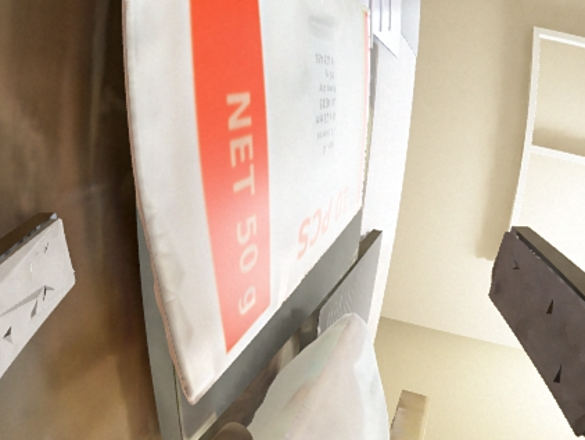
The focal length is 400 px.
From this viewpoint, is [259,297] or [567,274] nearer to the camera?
[567,274]

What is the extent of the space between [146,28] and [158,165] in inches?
1.22

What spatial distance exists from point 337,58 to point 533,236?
5.30 inches

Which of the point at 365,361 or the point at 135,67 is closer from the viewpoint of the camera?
the point at 135,67

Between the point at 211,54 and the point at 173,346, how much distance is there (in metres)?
0.076

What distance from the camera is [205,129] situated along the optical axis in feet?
0.324

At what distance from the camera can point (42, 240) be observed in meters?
0.062

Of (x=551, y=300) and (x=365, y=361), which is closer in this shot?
(x=551, y=300)

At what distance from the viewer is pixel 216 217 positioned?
108mm

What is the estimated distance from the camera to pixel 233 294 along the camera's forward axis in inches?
4.71

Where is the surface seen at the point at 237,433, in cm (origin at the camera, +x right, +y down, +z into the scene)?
(-2.5, 10.0, 16.7)

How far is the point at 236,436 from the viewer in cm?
16.6

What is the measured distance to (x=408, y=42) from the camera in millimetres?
482

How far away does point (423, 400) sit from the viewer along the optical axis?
11.19 inches

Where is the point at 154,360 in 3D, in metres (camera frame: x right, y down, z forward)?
(-0.045, 0.046, 0.120)

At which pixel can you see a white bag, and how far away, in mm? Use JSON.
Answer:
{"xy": [323, 400], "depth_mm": 175}

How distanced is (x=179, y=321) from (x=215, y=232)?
0.026m

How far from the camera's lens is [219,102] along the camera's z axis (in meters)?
0.102
